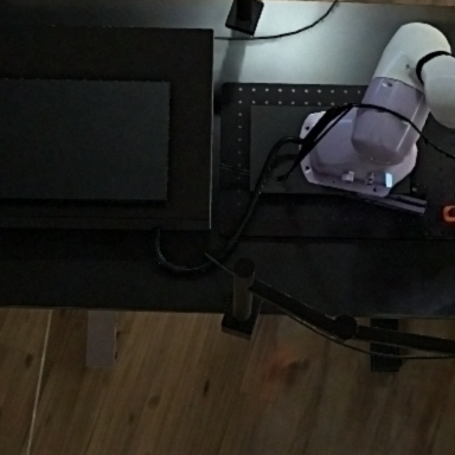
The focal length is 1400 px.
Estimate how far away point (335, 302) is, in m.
2.61
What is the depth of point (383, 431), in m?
3.43
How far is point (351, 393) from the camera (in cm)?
344.9
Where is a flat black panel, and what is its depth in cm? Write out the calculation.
Pixel: (81, 151)
Opposite edges: (82, 201), (85, 80)
Size in the image = sqrt((85 - 82)^2 + (201 - 80)^2) = 121 px
Real size ≈ 23.0 cm
Distance = focal length * real size / size in the image = 1400 * 23.0 / 121 = 266.1 cm
